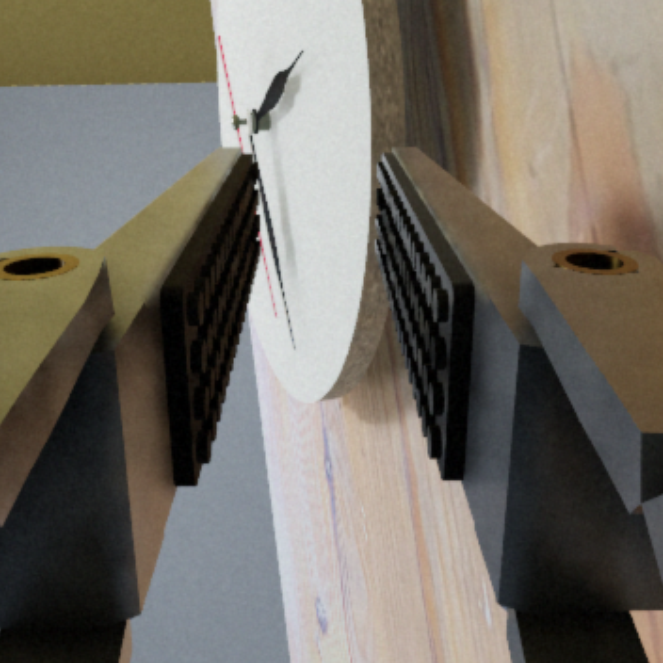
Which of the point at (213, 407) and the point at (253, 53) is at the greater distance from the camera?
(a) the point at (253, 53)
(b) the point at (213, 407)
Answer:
(a)
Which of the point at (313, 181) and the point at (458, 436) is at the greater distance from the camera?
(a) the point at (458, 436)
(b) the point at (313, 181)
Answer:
(b)
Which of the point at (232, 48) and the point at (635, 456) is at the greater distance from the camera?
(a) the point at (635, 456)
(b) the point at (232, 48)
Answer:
(b)
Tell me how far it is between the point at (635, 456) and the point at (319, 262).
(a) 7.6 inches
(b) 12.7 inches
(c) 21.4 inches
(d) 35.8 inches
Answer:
(a)
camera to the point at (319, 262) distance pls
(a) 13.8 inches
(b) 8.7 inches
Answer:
(b)
